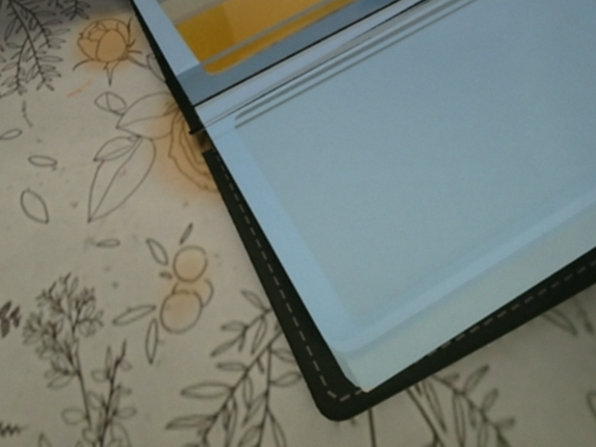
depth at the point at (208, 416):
66 mm
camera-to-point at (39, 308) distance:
75 mm
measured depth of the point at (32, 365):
71 mm
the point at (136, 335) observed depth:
72 mm
